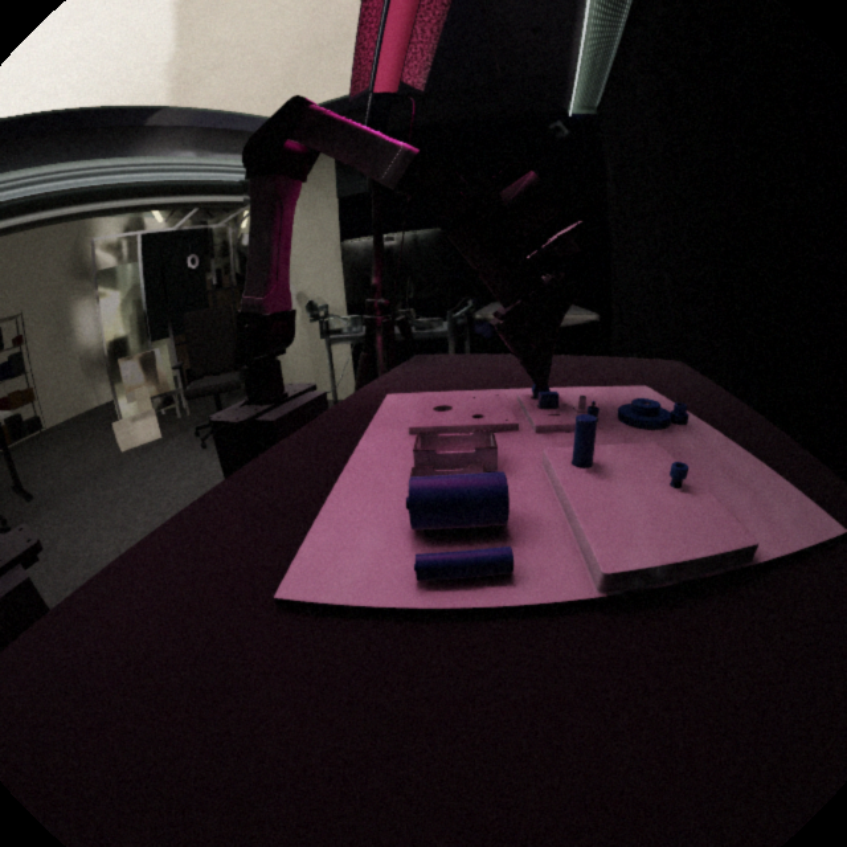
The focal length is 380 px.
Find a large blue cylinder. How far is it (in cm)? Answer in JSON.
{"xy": [461, 503], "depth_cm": 21.3}
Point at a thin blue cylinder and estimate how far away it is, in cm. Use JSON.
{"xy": [490, 567], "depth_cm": 18.0}
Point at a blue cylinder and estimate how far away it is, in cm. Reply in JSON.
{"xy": [581, 432], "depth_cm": 25.2}
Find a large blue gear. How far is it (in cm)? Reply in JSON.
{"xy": [639, 420], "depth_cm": 35.0}
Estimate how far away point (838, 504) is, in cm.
17.6
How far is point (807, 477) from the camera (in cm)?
22.3
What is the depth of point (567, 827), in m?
0.066
